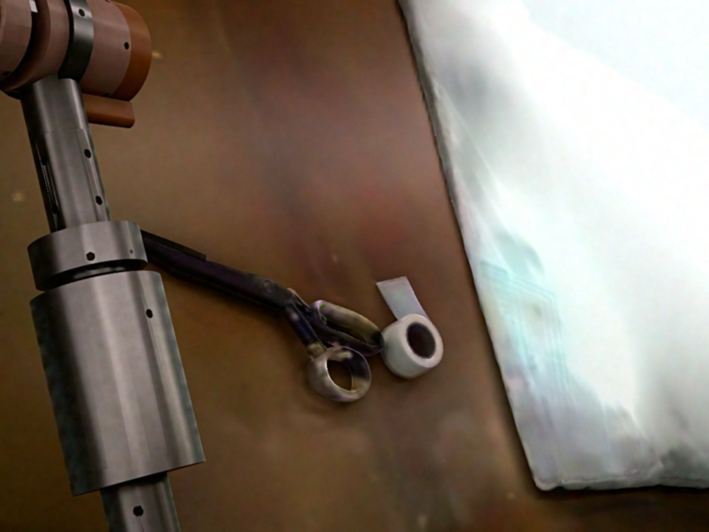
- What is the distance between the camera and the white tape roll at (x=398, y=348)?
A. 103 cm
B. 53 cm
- A. 103 cm
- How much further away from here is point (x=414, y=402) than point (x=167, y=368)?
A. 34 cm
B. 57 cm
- B. 57 cm
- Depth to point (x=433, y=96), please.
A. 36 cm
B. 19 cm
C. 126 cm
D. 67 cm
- C. 126 cm
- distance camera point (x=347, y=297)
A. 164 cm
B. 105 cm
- B. 105 cm
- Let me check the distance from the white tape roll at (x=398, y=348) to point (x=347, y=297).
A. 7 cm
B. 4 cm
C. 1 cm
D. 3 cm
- A. 7 cm
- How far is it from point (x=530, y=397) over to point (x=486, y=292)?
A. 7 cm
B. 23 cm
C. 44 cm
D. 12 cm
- D. 12 cm
